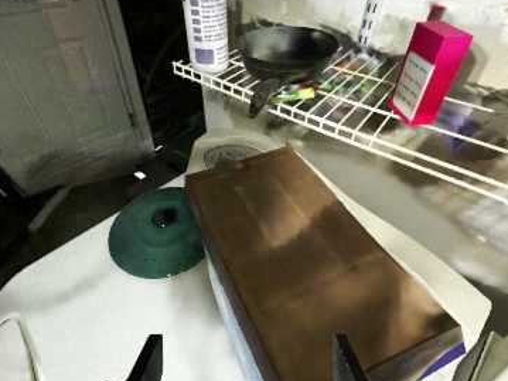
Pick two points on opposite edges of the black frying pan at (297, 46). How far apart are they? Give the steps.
Physical size ≈ 14.8 cm
Edge pixels: (249, 74), (331, 59)
Apparent size = sqrt((331 - 249)^2 + (74 - 59)^2) = 83 px
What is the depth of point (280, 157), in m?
0.416
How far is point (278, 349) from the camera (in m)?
0.225
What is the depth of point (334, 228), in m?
0.313
